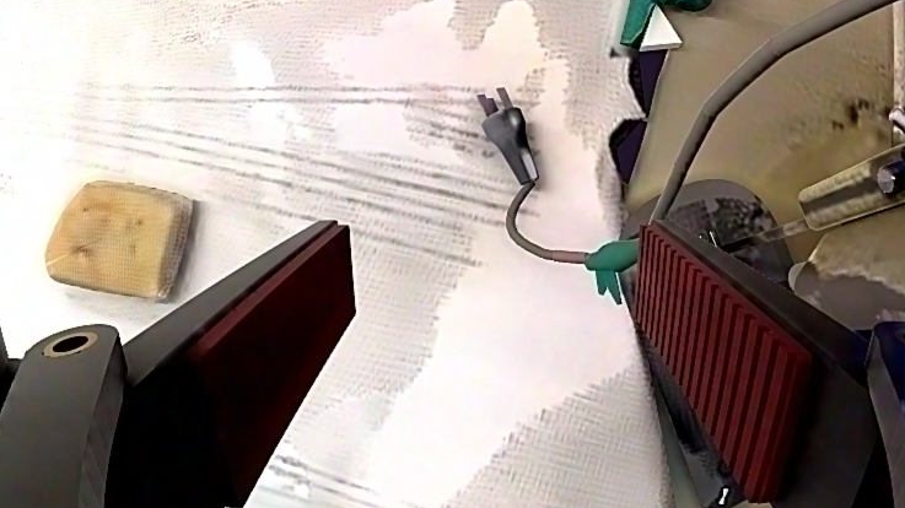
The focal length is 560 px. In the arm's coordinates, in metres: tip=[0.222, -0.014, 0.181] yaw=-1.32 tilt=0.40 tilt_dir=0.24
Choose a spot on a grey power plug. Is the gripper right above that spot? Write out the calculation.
Grey power plug: at (515, 136)
Spot straight below the gripper: (492, 308)
Offset right in the image: about 0.013 m
Offset up in the image: about 0.105 m
Image right, in the arm's axes = (cos(yaw), sin(yaw)) = (cos(-1.32), sin(-1.32)) = (0.248, -0.969)
Image up, in the arm's axes = (-sin(yaw), cos(yaw)) = (0.969, 0.248)
Move = offset right * image right + offset up * image up = 0.013 * (0.248, -0.969) + 0.105 * (0.969, 0.248) = (0.105, 0.013) m
Goal = tip + move = (0.222, -0.014) + (0.105, 0.013) = (0.327, -0.001) m
Distance to move = sqrt(0.105^2 + 0.013^2) = 0.106 m
Lined up (within 0.02 m)? 0.106 >= 0.02, so no
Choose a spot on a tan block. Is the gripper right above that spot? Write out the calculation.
Tan block: at (111, 222)
Spot straight below the gripper: (492, 308)
Offset right in the image: about -0.275 m
Offset up in the image: about 0.061 m
Image right, in the arm's axes = (cos(yaw), sin(yaw)) = (cos(-1.32), sin(-1.32)) = (0.248, -0.969)
Image up, in the arm's axes = (-sin(yaw), cos(yaw)) = (0.969, 0.248)
Move = offset right * image right + offset up * image up = -0.275 * (0.248, -0.969) + 0.061 * (0.969, 0.248) = (-0.009, 0.282) m
Goal = tip + move = (0.222, -0.014) + (-0.009, 0.282) = (0.213, 0.268) m
Distance to move = sqrt((-0.009)^2 + 0.282^2) = 0.282 m
Lined up (within 0.02 m)? 0.282 >= 0.02, so no
